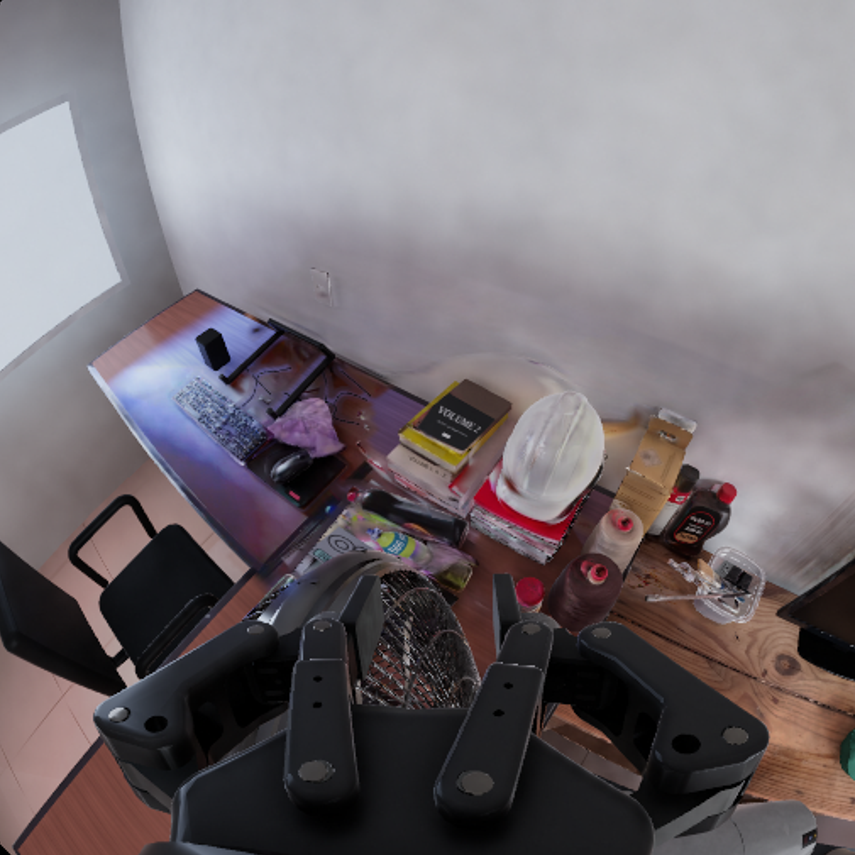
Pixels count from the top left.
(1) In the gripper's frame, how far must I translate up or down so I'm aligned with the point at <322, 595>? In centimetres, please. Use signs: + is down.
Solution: 6
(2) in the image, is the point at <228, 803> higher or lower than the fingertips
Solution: lower
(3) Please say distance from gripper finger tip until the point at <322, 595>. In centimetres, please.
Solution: 15
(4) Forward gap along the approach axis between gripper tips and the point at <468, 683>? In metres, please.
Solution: 0.19
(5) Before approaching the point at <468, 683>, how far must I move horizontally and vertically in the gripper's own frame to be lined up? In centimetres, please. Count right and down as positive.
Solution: 1, 19
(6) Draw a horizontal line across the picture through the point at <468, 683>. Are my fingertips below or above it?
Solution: above
